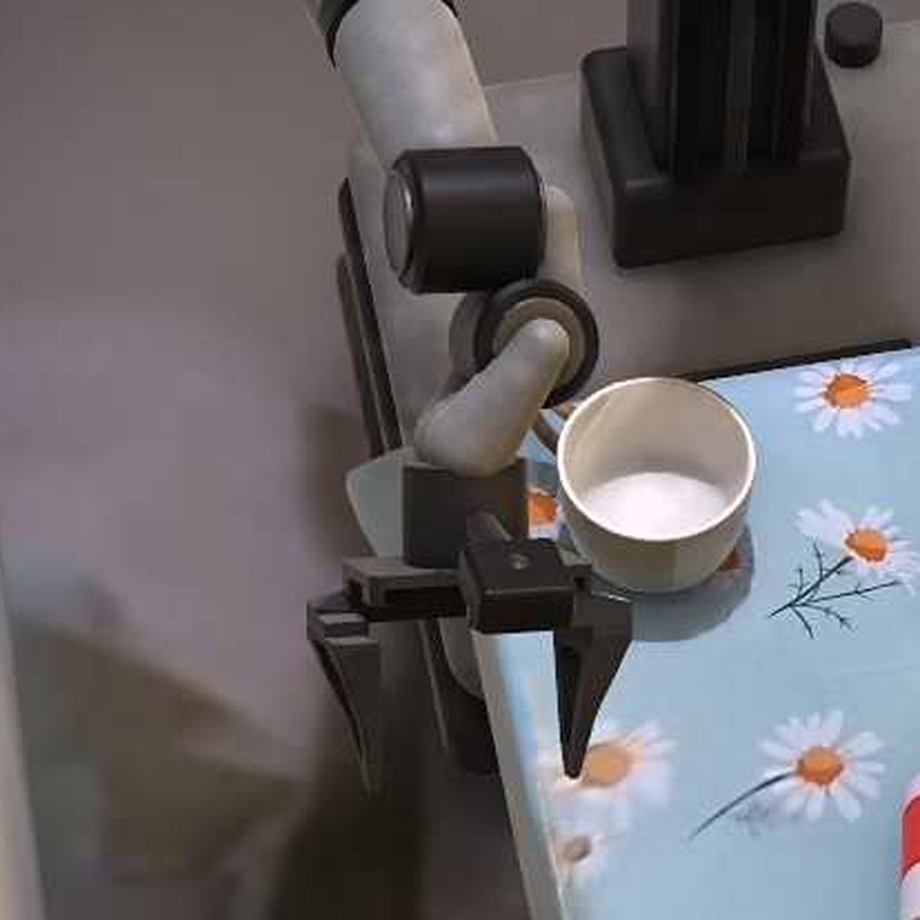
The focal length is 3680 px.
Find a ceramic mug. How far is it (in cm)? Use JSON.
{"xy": [678, 465], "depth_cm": 198.7}
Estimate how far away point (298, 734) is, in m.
2.49
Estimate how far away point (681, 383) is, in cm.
194.0
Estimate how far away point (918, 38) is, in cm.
256.2
